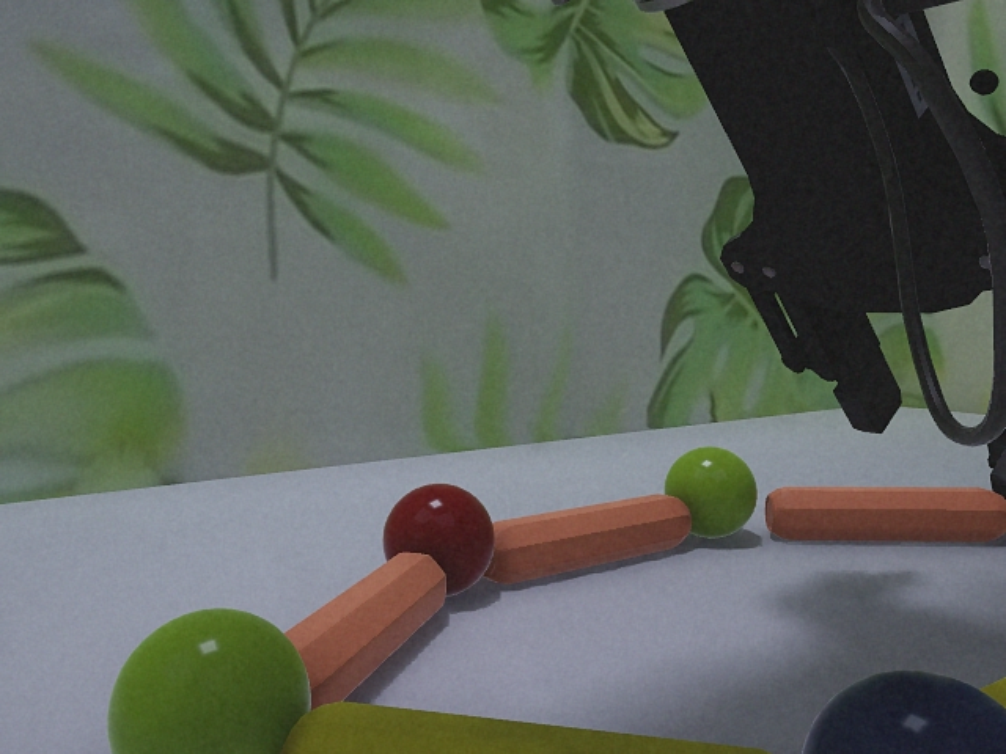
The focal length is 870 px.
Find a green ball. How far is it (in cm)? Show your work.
Location: (720, 511)
Endpoints: (686, 452), (740, 528)
Apparent span = sqrt((740 - 686)^2 + (528 - 452)^2) = 93 px
Real span ≈ 3.3 cm
Distance = focal length * real span / apparent span = 870 * 3.3 / 93 = 30.9 cm
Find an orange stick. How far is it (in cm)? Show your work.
Location: (527, 545)
Endpoints: (580, 507), (590, 566)
Apparent span = sqrt((590 - 580)^2 + (566 - 507)^2) = 60 px
Real span ≈ 2.0 cm
Distance = focal length * real span / apparent span = 870 * 2.0 / 60 = 29.0 cm
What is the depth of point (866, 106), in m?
0.180
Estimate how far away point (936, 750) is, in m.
0.114
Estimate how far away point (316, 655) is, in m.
0.178
